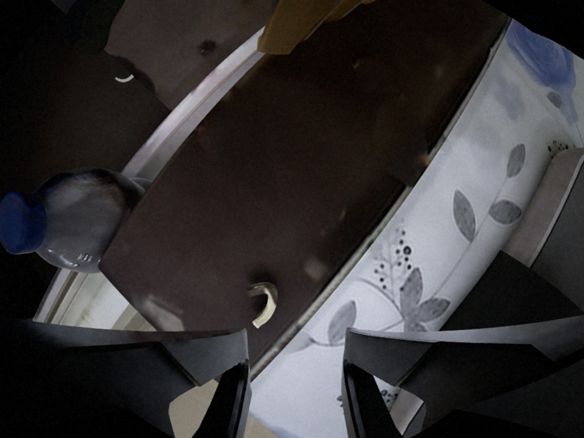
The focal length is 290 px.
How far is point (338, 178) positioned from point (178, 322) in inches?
4.84

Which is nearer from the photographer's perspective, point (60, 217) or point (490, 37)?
point (60, 217)

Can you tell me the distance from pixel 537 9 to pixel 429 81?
7.01 inches

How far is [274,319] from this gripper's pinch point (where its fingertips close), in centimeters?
6.7

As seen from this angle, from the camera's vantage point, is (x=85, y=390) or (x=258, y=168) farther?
(x=258, y=168)

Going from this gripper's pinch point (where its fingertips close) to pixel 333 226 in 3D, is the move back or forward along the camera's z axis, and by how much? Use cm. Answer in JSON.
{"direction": "forward", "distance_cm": 6.6}

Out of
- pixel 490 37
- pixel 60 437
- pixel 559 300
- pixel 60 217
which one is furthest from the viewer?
pixel 490 37

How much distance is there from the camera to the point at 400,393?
14.2 centimetres

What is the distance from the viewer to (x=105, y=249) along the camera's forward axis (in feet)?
0.526

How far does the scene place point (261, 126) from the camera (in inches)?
6.03

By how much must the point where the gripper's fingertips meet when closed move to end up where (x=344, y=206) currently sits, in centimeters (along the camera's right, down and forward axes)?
(2.7, -4.9, 6.6)

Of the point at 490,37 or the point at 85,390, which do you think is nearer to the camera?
the point at 85,390

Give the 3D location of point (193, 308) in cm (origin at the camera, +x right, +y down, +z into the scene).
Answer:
(-5.6, 5.1, 15.2)

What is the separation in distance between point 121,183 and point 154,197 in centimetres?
5.1

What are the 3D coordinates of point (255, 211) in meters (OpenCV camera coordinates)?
(-0.019, -0.004, 0.153)

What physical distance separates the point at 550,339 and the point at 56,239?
0.639 feet

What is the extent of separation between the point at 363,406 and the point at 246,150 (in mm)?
132

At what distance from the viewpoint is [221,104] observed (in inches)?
6.02

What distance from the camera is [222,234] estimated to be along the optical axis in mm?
152

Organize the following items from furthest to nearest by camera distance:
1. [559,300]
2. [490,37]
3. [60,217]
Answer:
[490,37], [60,217], [559,300]

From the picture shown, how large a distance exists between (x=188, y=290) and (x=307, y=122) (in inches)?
4.51

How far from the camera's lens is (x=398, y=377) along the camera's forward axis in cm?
4.0

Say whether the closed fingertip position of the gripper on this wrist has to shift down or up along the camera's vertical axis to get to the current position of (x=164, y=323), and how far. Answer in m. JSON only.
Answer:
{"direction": "down", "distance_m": 0.020}

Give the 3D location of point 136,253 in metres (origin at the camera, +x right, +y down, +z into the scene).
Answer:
(-0.091, 0.020, 0.151)

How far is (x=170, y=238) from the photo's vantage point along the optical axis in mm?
152

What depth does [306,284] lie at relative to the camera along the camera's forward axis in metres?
0.153

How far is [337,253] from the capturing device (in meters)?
0.153
